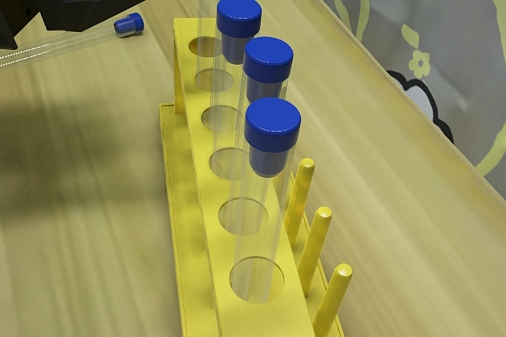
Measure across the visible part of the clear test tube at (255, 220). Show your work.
True size: about 1.5 cm
Edges: (237, 218), (281, 223)
Size in the image = sqrt((281 - 237)^2 + (223 - 218)^2) = 44 px
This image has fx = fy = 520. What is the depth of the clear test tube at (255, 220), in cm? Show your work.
Depth = focal length * true size / size in the image = 520 * 1.5 / 44 = 17.7 cm
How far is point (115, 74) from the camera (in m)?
0.41
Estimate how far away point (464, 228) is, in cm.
35.7
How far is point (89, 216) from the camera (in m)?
0.32
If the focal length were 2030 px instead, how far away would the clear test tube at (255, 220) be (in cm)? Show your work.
Depth = focal length * true size / size in the image = 2030 * 1.5 / 44 = 69.2 cm
